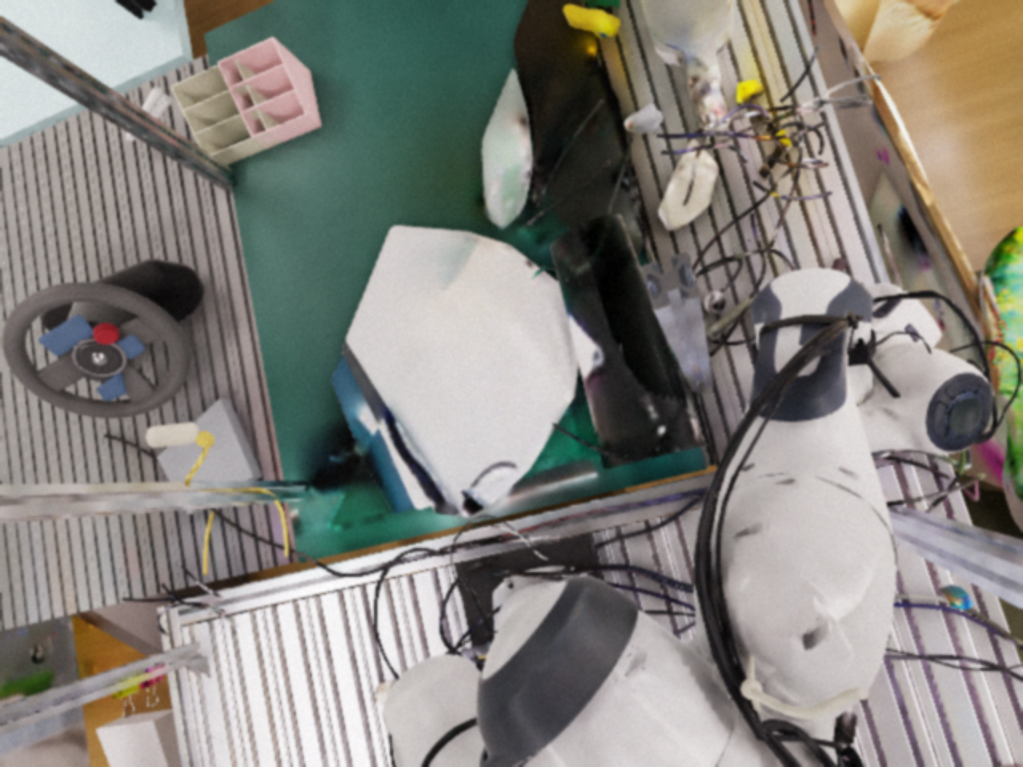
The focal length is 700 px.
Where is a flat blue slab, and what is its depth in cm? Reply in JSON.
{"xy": [346, 393], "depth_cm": 114.3}
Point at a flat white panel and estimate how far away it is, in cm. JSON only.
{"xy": [464, 315], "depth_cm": 108.2}
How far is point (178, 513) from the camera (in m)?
1.22
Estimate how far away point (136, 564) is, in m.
1.24
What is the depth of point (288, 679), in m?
1.10
